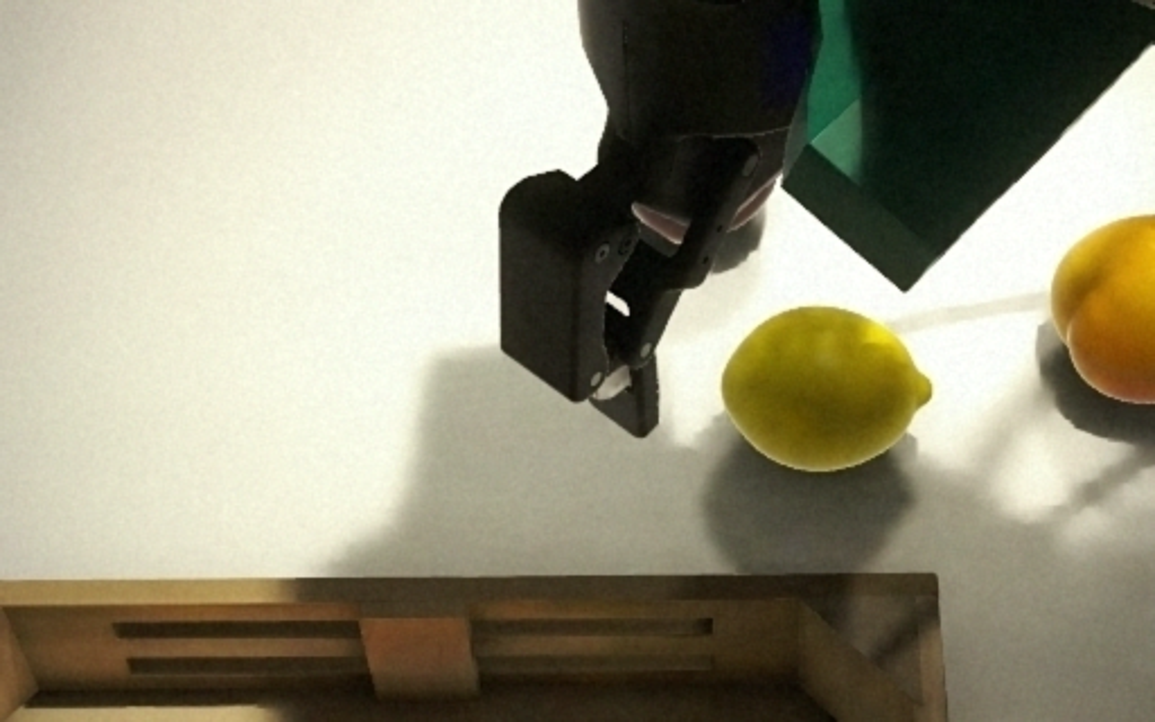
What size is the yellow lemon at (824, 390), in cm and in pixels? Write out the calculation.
Actual span ~ 5.5 cm
Endpoints: (759, 325), (885, 451)
Span in the image = sqrt((885 - 759)**2 + (451 - 325)**2) = 178 px
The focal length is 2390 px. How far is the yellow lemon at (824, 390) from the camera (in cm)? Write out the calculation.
Depth = focal length * actual span / span in the image = 2390 * 5.5 / 178 = 73.8 cm
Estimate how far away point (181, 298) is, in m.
0.819
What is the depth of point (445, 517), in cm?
75.9
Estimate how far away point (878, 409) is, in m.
0.728
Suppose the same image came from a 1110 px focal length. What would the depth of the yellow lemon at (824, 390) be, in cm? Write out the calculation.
Depth = focal length * actual span / span in the image = 1110 * 5.5 / 178 = 34.3 cm
